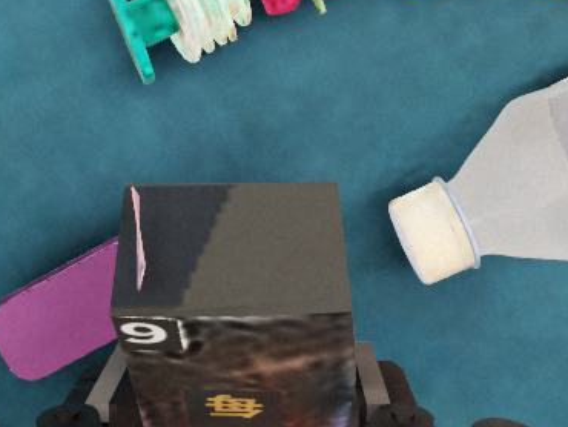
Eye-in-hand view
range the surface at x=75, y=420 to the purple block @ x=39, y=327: 5 inches.
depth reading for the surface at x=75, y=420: 6 inches.
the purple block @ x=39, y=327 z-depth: 10 inches.
